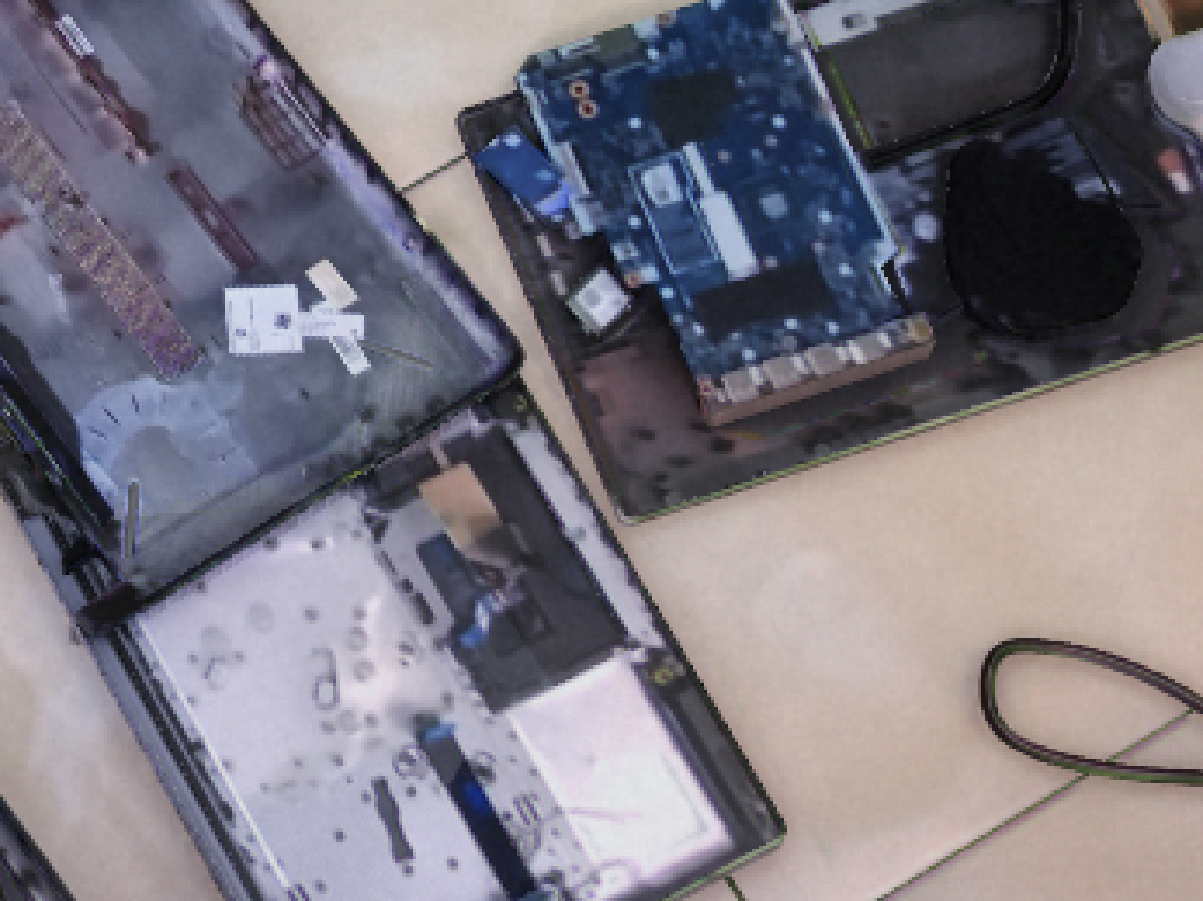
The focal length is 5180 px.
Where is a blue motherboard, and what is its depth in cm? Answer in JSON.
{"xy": [733, 209], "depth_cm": 236.9}
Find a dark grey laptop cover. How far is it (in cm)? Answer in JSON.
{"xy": [168, 171], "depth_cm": 239.9}
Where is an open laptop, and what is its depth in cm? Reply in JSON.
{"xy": [948, 57], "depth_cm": 241.0}
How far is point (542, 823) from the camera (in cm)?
225.9
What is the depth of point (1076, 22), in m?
2.402
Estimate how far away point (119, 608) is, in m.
2.284
